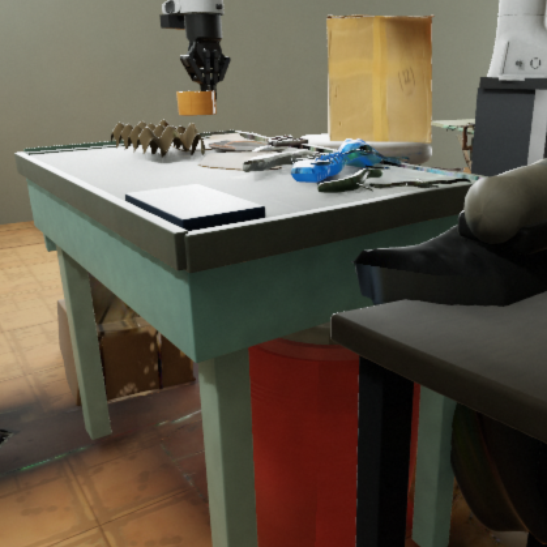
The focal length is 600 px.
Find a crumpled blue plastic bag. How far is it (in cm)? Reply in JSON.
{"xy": [355, 150], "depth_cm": 94.4}
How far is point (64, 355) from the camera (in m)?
1.765
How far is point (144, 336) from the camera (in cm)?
161.8
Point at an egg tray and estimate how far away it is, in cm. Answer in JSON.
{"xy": [188, 139], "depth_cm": 111.1}
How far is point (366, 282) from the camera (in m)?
0.635
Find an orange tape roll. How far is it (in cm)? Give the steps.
Pixel: (193, 102)
Edges: (177, 103), (215, 103)
Size in pixels = 215 − 177 = 38 px
Real size ≈ 7.7 cm
Distance = focal length × real size / size in pixels = 600 × 7.7 / 38 = 121.6 cm
